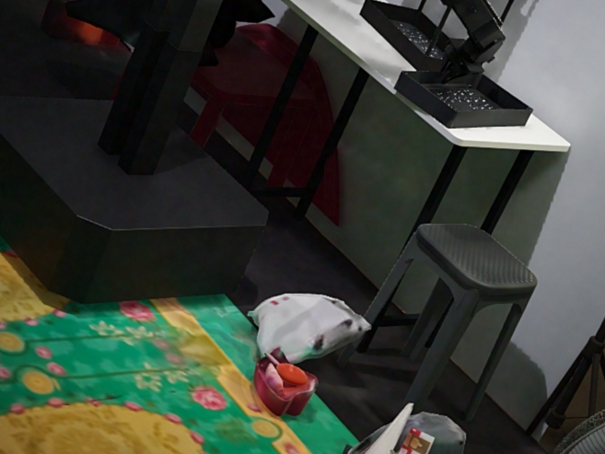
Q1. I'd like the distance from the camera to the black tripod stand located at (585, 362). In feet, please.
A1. 12.4 feet.

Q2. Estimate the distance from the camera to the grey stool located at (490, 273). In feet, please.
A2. 11.9 feet.

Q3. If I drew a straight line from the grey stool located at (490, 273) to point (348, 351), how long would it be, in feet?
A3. 1.5 feet.

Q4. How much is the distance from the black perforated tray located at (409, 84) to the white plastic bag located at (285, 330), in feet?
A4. 2.2 feet.

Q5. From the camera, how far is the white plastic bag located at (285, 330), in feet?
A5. 12.2 feet.

